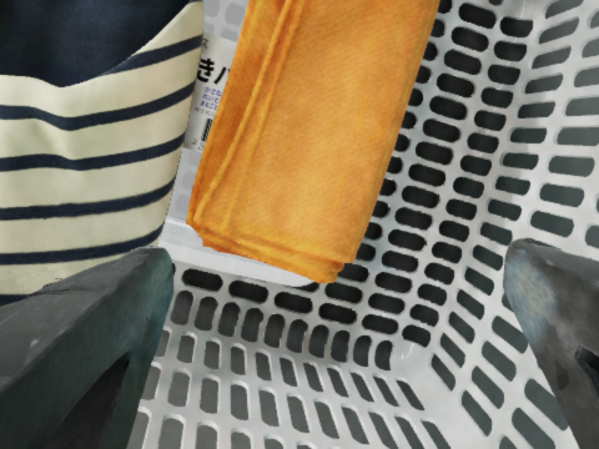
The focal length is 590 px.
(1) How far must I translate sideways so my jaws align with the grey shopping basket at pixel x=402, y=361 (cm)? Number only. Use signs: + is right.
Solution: +6.0
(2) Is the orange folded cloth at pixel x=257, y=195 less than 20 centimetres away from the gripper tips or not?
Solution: Yes.
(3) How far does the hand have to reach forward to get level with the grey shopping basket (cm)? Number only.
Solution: 17.8
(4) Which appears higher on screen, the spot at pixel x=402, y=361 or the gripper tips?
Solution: The gripper tips.
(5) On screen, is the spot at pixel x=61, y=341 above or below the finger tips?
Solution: Below.
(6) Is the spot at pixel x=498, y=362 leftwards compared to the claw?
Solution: No.
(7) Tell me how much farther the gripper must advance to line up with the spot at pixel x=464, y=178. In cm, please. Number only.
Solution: 24.5
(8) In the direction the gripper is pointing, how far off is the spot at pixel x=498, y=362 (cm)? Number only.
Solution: 19.5
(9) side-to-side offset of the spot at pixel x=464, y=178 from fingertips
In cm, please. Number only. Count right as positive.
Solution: +10.0
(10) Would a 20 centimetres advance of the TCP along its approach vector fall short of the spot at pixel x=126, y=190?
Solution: No.
